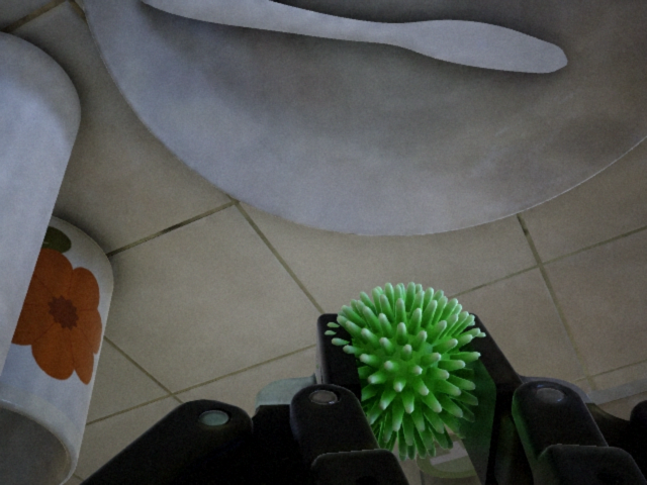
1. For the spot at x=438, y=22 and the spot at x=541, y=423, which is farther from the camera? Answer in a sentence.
Depth comparison of the spot at x=438, y=22 and the spot at x=541, y=423: the farther is the spot at x=438, y=22.
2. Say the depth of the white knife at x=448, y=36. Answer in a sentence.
The distance from the camera to the white knife at x=448, y=36 comes out to 0.259 metres.
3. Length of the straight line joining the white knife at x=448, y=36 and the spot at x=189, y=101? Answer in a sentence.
Taking depth into account, the white knife at x=448, y=36 and the spot at x=189, y=101 are 0.095 metres apart.
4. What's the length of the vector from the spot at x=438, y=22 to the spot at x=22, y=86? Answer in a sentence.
Between the spot at x=438, y=22 and the spot at x=22, y=86, the distance is 0.145 metres.
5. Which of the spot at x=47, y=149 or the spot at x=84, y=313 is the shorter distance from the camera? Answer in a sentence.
In the comparison between the spot at x=47, y=149 and the spot at x=84, y=313, the closer to the camera is the spot at x=47, y=149.
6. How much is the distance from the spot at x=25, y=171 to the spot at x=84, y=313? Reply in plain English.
Straight-line distance, the spot at x=25, y=171 to the spot at x=84, y=313: 0.094 metres.
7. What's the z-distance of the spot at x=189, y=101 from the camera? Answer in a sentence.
From the lens, the spot at x=189, y=101 is about 0.267 metres away.
